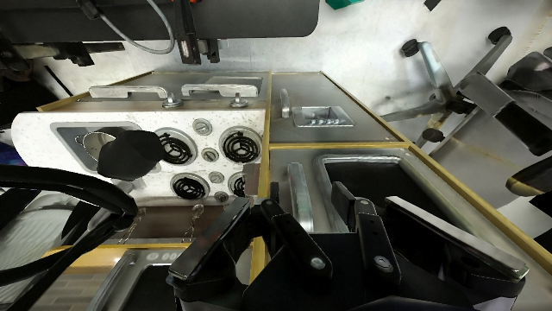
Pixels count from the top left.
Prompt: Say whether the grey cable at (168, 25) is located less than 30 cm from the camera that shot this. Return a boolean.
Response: true

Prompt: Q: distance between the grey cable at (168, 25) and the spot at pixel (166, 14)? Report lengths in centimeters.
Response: around 5.7 cm

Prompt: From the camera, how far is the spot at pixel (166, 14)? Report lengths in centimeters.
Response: around 24.5 cm

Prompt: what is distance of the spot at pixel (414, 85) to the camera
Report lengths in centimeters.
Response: around 98.7 cm

